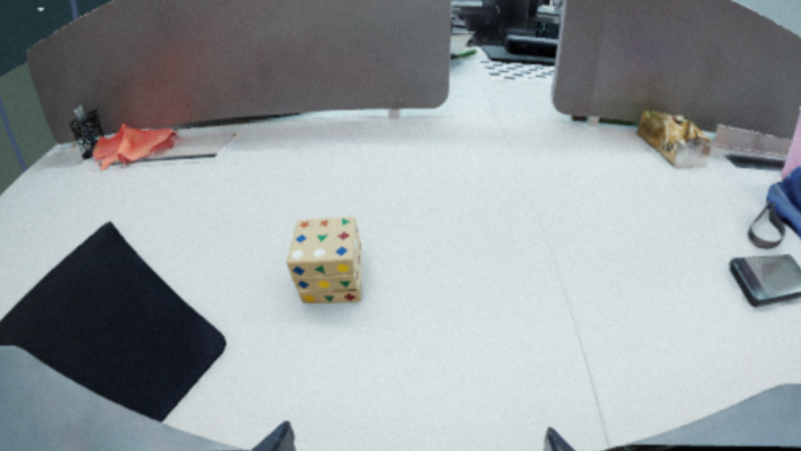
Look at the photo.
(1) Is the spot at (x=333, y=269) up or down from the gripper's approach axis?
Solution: down
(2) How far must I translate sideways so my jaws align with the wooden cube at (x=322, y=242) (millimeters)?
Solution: left by 88
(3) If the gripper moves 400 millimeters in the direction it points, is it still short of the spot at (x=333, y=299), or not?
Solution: No
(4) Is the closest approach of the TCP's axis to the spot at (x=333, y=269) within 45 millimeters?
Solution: No
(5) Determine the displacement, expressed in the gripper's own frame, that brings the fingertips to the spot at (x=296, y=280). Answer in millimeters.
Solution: left by 113, then down by 25, then forward by 181
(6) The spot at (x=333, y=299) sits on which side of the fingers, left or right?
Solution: left
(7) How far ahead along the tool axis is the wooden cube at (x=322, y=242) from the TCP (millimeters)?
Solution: 194
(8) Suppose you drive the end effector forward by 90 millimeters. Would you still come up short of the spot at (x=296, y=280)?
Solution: Yes
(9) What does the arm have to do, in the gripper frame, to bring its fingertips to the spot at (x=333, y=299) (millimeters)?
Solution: left by 84, then down by 48, then forward by 194
